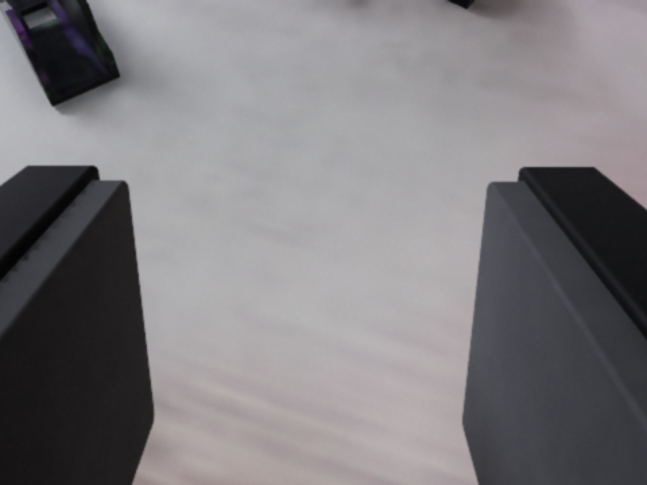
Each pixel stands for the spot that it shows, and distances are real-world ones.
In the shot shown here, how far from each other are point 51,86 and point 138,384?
0.106 meters

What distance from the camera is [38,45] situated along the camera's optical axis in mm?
163

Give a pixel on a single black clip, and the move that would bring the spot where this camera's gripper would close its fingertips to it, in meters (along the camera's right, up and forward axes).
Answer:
(72,43), offset (-0.057, 0.053, 0.095)

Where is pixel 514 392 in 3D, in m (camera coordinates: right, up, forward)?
(0.014, -0.011, 0.053)

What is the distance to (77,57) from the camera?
16.1 cm

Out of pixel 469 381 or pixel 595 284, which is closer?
pixel 595 284

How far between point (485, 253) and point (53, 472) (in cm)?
3.9

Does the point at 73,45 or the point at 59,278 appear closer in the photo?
the point at 59,278

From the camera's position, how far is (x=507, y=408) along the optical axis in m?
0.055

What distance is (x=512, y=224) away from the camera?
5.4 cm

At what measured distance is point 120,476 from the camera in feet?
0.199

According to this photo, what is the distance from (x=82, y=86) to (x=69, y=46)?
0.014m

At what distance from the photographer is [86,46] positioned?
6.42 inches

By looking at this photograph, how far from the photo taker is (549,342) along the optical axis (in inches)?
1.78

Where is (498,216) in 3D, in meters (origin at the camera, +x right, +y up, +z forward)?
(0.014, 0.002, 0.059)

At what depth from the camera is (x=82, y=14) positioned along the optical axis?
15.1cm

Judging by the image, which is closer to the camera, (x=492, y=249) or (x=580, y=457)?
(x=580, y=457)

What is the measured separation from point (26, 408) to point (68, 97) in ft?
0.422
